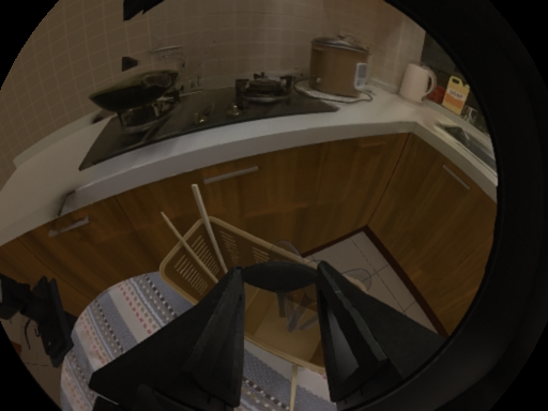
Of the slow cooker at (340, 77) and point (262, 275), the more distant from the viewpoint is the slow cooker at (340, 77).
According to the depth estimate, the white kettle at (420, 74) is seventy-eight centimetres from the camera.
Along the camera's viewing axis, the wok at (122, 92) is thirty-eight centimetres out.
